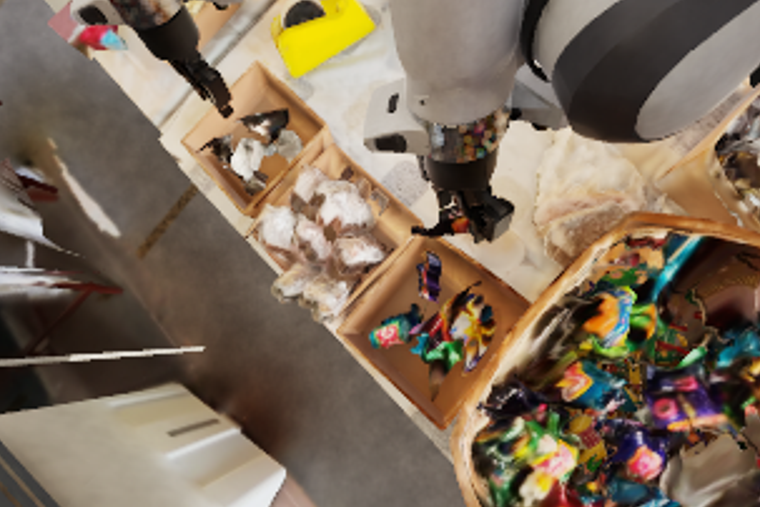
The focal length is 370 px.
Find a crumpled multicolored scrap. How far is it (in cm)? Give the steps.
Pixel: (477, 320)
Endpoints: (441, 307), (481, 356)
Span in pixels = sqrt((481 - 441)**2 + (356 - 307)**2) = 63 px
Actual span ~ 10.0 cm
Distance = focal length * actual span / span in pixels = 370 * 10.0 / 63 = 58.7 cm
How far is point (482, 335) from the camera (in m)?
0.591
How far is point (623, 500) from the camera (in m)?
0.472
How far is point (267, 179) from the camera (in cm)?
78.9
